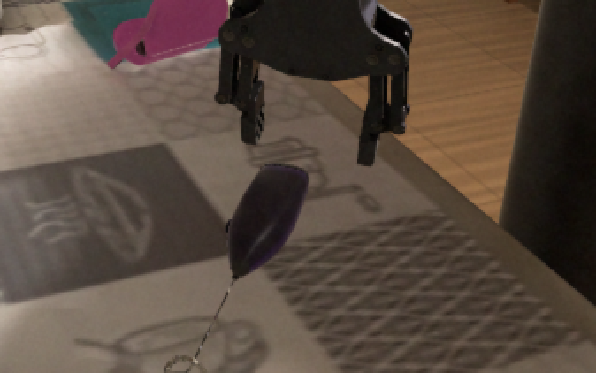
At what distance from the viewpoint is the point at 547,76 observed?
90.5 cm

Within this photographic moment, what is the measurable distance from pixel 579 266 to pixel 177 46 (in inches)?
17.23

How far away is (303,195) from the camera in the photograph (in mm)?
612

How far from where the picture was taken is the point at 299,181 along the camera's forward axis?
617 mm

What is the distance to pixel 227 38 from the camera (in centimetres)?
48.7

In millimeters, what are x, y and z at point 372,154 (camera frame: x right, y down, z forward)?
(37, -16, 521)

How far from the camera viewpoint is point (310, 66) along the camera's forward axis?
0.49 metres

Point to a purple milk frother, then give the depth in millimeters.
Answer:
[280,190], 601 millimeters

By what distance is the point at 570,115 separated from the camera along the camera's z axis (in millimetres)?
900

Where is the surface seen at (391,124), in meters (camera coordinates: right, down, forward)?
(0.046, -0.030, 0.506)

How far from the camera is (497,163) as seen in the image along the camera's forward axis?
238.0 centimetres

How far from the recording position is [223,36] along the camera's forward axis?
487mm
